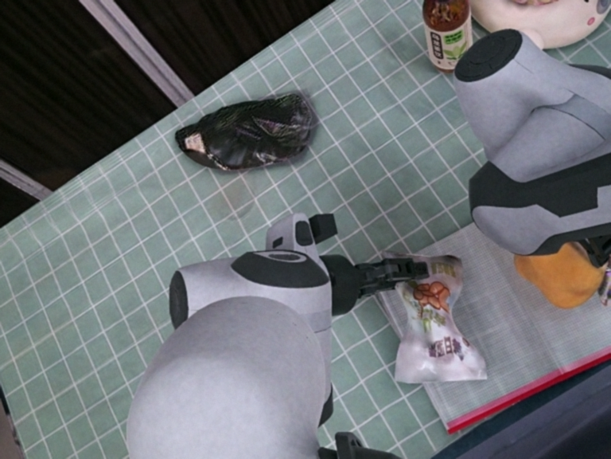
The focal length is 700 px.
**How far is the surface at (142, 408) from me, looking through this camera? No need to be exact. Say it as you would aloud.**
thirty-six centimetres

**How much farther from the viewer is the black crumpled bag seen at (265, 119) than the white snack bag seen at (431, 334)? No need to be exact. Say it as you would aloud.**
twenty centimetres

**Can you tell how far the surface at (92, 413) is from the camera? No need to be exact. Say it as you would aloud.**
one hundred eight centimetres

